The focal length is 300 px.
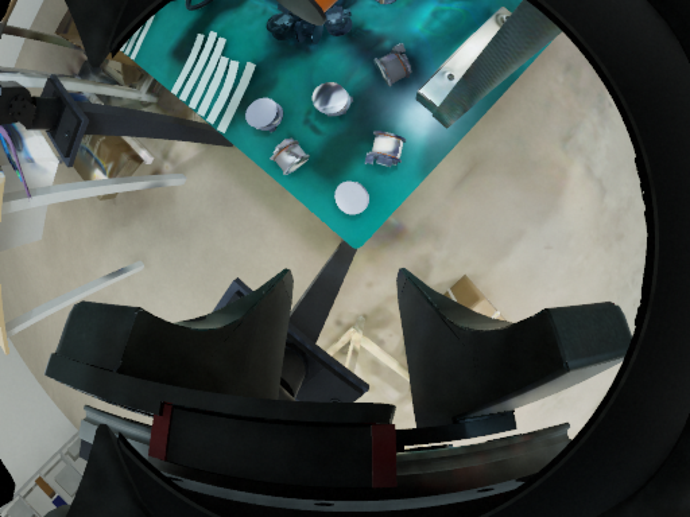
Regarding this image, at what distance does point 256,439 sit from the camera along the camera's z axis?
30mm

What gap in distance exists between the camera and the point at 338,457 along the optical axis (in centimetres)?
2.8

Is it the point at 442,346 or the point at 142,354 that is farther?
the point at 442,346

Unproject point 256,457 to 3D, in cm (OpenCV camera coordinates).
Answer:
(-1.0, 2.3, 2.8)

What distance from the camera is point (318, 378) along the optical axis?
14.15 inches

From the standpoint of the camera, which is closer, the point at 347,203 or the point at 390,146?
the point at 390,146

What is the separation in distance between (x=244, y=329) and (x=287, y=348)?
0.900 feet

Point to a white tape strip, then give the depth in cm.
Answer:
[227,88], 28.9 cm

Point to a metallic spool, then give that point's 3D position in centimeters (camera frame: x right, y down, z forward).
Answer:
(293,154), at (-5.1, -10.3, 27.8)

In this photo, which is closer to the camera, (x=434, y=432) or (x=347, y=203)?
(x=434, y=432)

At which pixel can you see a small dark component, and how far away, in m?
(338, 24), 0.241 m

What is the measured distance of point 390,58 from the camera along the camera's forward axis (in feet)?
0.778

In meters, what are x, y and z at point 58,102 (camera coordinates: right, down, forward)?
(-0.513, -0.279, 0.302)

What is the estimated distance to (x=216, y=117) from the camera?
0.988 feet

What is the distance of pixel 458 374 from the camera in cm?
7.0

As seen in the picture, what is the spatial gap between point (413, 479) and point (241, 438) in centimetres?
2.2

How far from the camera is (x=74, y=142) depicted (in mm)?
335

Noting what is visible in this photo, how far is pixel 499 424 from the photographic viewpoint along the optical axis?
0.069 meters

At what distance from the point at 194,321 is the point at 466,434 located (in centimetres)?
8.3
